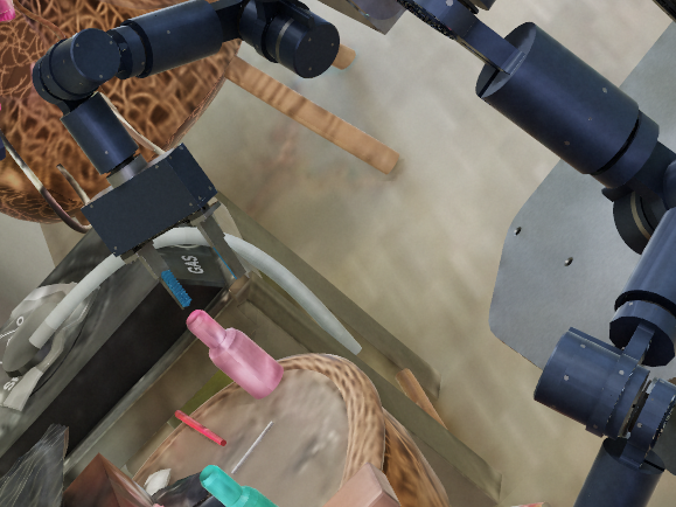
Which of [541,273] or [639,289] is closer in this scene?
[639,289]

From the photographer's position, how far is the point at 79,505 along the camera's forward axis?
3215 mm

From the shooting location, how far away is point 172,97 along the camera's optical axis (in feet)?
14.053

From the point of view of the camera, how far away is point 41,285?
373.9 cm

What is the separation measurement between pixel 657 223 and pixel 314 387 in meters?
0.819

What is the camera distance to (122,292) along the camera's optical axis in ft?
11.553

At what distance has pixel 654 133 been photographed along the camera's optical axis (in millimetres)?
2470

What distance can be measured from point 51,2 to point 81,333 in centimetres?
77.6

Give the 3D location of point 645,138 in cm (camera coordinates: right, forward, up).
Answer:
(27.4, 246.2, 10.3)

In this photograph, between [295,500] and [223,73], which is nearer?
[295,500]

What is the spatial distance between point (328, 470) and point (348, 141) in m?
1.383

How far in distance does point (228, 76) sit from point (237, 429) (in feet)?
3.842

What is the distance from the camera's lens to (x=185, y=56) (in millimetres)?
3305

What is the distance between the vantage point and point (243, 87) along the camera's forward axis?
4389mm

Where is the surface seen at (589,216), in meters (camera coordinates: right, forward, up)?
(0.286, 3.135, 0.042)

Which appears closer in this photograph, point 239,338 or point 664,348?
point 664,348

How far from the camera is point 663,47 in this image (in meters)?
3.245
